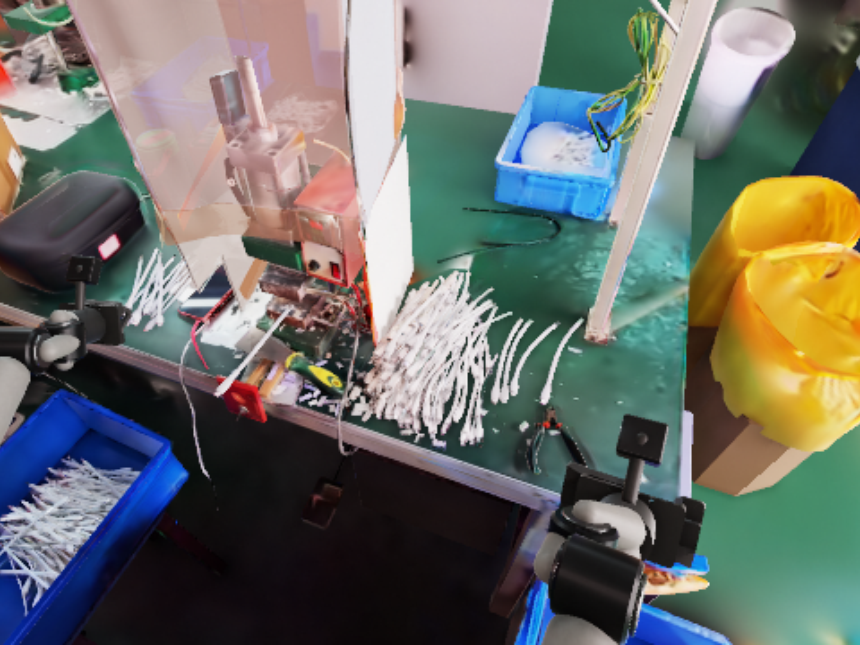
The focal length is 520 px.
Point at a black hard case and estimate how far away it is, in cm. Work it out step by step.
Position in the image: (47, 240)
Edges: (7, 275), (136, 185)
Span in the image = sqrt((136 - 7)**2 + (275 - 185)**2) = 157 px
True span ~ 30.3 cm
Distance from the camera = focal length * true span / span in the image = 520 * 30.3 / 157 = 100.4 cm
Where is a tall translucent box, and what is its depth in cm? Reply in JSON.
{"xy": [223, 176], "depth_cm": 65.1}
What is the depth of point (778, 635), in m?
1.25
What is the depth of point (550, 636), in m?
0.39
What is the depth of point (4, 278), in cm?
108.7
